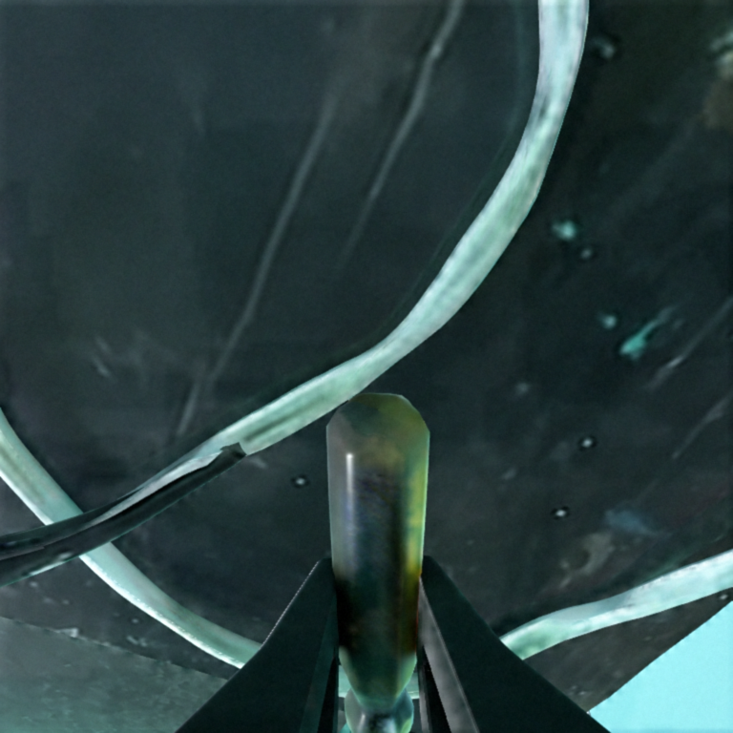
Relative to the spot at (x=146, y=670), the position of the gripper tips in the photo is higher.
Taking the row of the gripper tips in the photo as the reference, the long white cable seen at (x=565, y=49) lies above it.
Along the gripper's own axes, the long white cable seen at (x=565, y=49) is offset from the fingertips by 3.1 cm right, 8.9 cm up and 2.6 cm forward.
